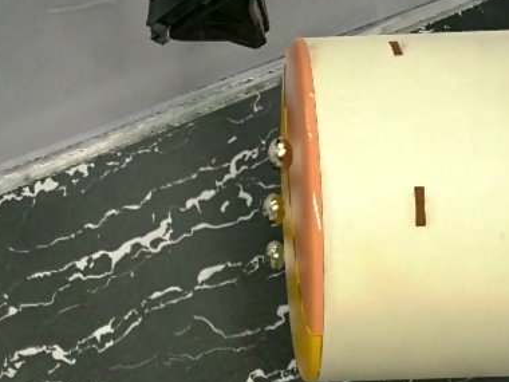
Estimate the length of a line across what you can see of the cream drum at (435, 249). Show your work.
Actual size ≈ 21.9 cm
Opposite edges: (429, 33), (440, 377)
Apparent size = √((440 - 429)² + (377 - 33)²) = 344 px
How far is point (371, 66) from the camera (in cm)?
55.0
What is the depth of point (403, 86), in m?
0.54
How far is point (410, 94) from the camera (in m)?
0.53
